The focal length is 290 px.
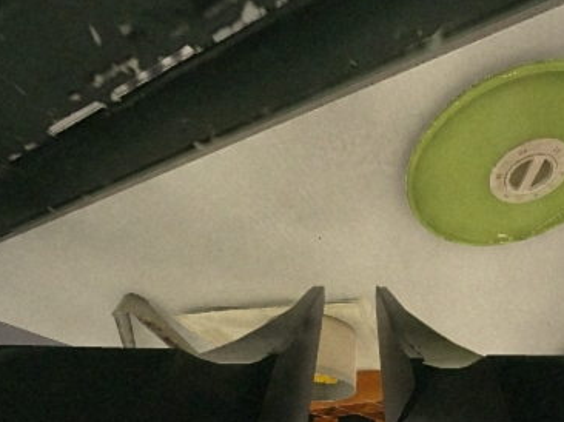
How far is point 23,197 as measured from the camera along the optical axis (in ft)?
0.995

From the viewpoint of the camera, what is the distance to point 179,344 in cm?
41.0

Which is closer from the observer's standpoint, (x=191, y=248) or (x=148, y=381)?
(x=148, y=381)

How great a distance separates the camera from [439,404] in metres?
0.039

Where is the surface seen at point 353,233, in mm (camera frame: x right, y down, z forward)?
(62, 19, 220)

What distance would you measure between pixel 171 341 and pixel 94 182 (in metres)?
0.225

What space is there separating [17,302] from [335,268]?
0.394 meters

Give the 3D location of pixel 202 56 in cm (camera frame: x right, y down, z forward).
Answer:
(-3.2, -7.5, 18.0)

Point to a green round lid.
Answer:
(470, 174)

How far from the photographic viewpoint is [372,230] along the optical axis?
213 mm

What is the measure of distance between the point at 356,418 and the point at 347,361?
0.348 metres

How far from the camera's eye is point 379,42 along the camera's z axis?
0.147 metres

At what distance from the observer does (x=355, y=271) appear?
25.3 centimetres

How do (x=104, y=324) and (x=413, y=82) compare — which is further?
(x=104, y=324)

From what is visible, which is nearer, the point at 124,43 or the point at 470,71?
the point at 470,71

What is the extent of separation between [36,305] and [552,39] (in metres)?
0.546

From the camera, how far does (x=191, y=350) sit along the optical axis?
0.433 meters

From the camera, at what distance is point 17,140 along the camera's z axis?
0.774 feet
